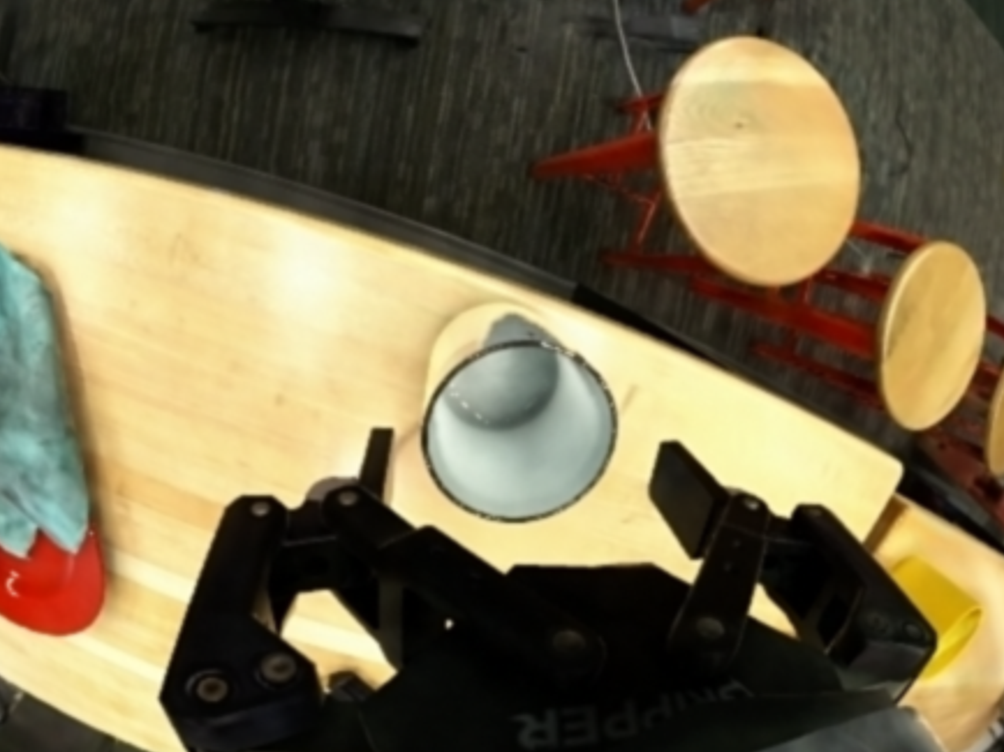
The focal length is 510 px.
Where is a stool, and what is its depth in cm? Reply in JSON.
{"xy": [729, 121], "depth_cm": 49.6}
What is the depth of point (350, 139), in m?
1.08
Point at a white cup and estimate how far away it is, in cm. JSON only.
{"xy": [521, 410], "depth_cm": 27.2}
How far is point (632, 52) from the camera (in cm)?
100.6
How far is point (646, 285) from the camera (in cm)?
121.8
